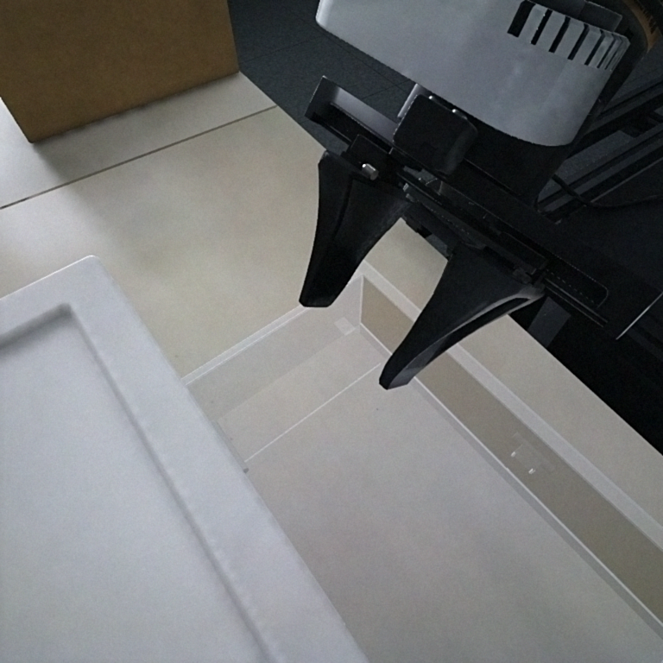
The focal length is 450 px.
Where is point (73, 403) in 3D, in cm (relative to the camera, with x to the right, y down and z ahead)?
(-9.1, 2.6, 16.1)

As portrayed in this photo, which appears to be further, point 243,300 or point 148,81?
point 148,81

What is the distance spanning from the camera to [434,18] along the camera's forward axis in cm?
9.5

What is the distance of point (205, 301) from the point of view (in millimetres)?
478

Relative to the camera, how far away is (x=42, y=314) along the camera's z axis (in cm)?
17.9

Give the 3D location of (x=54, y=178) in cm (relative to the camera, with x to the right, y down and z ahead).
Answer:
(-36.2, -20.0, 59.4)

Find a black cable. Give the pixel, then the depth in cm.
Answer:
(653, 198), 55.2 cm

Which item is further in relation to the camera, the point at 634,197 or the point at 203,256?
the point at 634,197

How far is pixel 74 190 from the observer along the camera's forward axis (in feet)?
1.90

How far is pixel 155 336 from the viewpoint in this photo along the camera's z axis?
45.5cm

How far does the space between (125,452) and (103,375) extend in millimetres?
33

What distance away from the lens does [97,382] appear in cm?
16.5

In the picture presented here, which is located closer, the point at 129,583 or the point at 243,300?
the point at 129,583

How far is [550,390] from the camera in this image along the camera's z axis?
415 millimetres

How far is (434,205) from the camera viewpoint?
0.515 feet

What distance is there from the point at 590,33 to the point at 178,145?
639 millimetres

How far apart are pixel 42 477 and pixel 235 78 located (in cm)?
73.5

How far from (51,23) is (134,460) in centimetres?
64.6
